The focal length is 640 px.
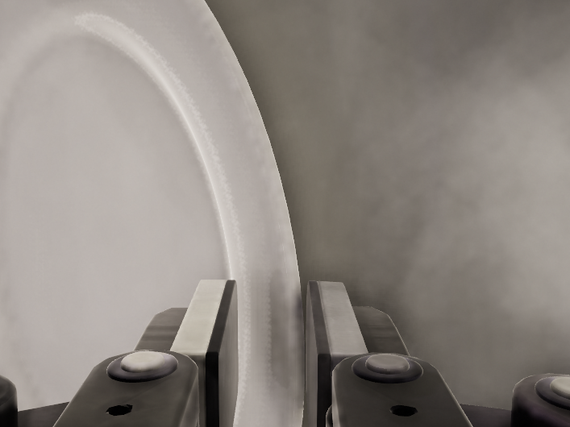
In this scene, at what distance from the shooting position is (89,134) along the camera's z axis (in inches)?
7.01

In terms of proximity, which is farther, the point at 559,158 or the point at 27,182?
the point at 27,182

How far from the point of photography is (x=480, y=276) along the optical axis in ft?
0.35

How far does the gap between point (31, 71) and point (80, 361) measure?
89 millimetres

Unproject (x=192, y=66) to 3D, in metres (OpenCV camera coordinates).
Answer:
(-0.018, -0.028, 0.122)

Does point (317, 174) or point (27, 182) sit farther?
point (27, 182)

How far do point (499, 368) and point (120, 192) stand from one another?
0.349ft

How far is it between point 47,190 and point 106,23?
0.224 ft

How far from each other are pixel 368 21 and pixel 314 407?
2.64 inches

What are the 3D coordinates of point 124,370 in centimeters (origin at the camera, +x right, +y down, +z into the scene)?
(-1.7, 1.7, 6.9)

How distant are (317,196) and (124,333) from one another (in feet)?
0.26

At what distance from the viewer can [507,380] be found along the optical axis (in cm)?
10.4

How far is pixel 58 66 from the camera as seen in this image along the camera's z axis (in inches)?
7.22

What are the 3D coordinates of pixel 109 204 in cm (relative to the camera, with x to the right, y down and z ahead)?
(-4.8, -0.3, 17.5)

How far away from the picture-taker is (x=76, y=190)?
0.19 meters

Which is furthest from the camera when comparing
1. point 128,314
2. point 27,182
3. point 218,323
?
point 27,182

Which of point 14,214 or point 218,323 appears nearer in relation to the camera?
point 218,323

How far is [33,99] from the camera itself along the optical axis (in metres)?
0.20

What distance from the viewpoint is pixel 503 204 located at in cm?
10.1

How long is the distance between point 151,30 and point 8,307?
136mm

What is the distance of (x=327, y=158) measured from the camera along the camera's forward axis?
4.92 inches

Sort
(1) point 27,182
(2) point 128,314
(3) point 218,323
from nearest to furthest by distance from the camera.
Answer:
(3) point 218,323 → (2) point 128,314 → (1) point 27,182

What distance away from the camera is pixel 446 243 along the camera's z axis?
4.29 inches
